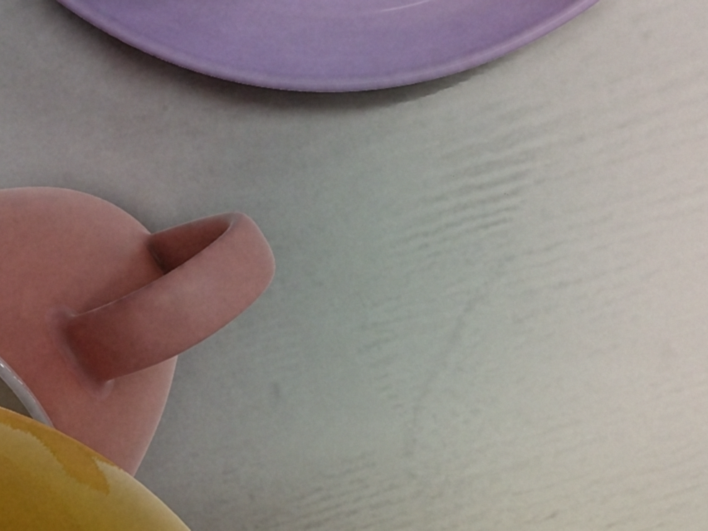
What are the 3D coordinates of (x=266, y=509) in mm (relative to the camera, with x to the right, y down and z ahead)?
(-27, 75, 270)

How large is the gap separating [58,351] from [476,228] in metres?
0.118

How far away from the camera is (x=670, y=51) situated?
216 mm

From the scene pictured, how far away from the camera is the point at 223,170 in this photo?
9.32 inches

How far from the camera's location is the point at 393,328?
0.810 feet

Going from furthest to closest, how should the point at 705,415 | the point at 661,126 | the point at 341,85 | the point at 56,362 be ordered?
the point at 705,415 → the point at 661,126 → the point at 341,85 → the point at 56,362

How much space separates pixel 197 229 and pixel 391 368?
0.078m

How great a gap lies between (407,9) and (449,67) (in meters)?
0.025

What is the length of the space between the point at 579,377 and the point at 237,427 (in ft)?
0.331

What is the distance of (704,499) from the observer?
0.255 metres

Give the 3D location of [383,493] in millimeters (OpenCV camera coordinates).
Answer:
(9, 69, 264)

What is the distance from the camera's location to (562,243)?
23.4 centimetres

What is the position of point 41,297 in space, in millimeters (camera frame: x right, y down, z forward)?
(-58, 6, 164)

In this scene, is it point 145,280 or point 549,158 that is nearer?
point 145,280

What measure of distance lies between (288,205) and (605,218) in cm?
8.5

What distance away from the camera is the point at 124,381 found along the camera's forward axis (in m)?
0.176

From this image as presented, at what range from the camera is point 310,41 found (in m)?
0.210

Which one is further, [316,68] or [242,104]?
[242,104]

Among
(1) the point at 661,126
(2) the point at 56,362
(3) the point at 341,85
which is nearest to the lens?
(2) the point at 56,362

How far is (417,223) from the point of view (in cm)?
23.6

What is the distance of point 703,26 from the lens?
0.701 ft

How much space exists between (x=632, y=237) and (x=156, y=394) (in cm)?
12.9

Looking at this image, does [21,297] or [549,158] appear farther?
[549,158]
